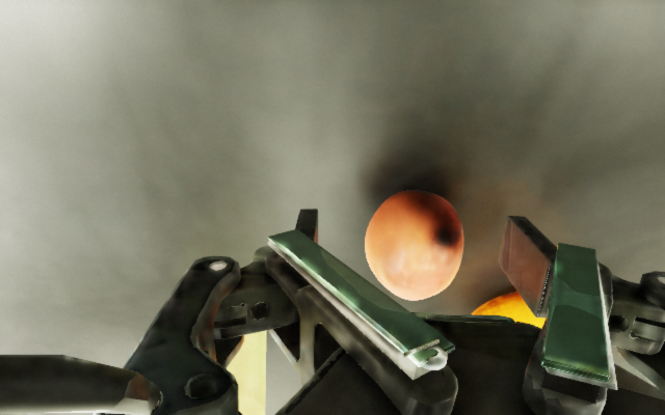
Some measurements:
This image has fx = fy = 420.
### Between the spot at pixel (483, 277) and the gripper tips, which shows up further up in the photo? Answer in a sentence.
The gripper tips are further up in the photo.

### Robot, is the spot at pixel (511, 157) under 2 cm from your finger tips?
Nope.

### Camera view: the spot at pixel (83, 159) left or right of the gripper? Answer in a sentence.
Relative to the end effector, the spot at pixel (83, 159) falls on the left.

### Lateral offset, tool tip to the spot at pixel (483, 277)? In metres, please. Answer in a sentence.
Measured sideways from the fingers, the position of the spot at pixel (483, 277) is 0.053 m to the right.

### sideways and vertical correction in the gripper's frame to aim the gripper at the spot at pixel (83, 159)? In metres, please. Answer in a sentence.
It's 0.140 m to the left and 0.023 m up in the gripper's frame.

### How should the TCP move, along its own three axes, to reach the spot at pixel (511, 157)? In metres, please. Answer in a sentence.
Move 0.043 m to the right, 0.026 m up and 0.011 m forward.

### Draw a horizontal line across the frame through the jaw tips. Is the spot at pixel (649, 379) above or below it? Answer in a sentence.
The spot at pixel (649, 379) appears below the jaw tips in the frame.

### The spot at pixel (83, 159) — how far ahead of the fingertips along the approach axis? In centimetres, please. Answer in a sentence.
Along the tool axis, the spot at pixel (83, 159) sits beyond the tool tip by 1.4 cm.

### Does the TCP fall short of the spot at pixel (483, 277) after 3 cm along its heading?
Yep.

